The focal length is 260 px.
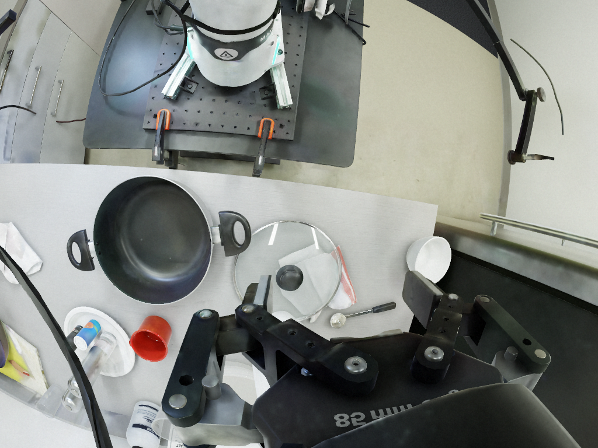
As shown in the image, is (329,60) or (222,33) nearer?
(222,33)

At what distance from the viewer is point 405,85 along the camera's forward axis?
1547mm

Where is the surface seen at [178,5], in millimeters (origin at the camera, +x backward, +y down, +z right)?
(-378, -480, -265)

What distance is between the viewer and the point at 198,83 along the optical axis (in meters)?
0.427

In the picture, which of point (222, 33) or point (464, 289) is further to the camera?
point (464, 289)

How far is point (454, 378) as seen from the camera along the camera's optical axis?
0.204 ft

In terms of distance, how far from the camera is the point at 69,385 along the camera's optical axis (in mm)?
296

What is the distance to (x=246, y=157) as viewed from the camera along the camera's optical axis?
4.320ft

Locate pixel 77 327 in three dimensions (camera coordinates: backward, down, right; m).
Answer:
(-0.467, 0.274, -0.585)

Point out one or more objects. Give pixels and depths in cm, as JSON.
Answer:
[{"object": "red cup", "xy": [157, 339], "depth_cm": 53.9}, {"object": "black cooking pot", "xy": [138, 233], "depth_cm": 49.3}, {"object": "blue salt shaker", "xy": [91, 332], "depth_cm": 44.6}, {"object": "red striped towel", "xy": [343, 295], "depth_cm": 58.8}, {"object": "drawer", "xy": [21, 138], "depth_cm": 54.8}]

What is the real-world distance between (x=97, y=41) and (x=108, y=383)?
1608 millimetres

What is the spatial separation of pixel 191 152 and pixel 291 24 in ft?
3.187

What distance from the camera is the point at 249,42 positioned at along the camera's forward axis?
284 millimetres

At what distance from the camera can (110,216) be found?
43.4 cm

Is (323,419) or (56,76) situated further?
(56,76)

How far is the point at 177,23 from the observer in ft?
1.276

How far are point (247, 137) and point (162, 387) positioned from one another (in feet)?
2.309

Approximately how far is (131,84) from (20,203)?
0.453m
